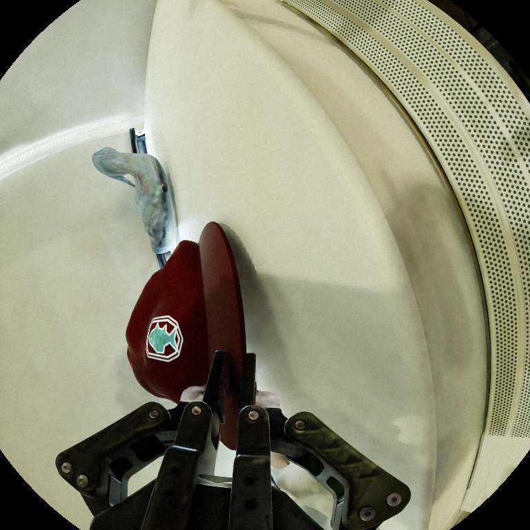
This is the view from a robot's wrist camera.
the grey cloth located at (155, 180) less than 600 mm from the end effector fingertips
Return a boolean. true
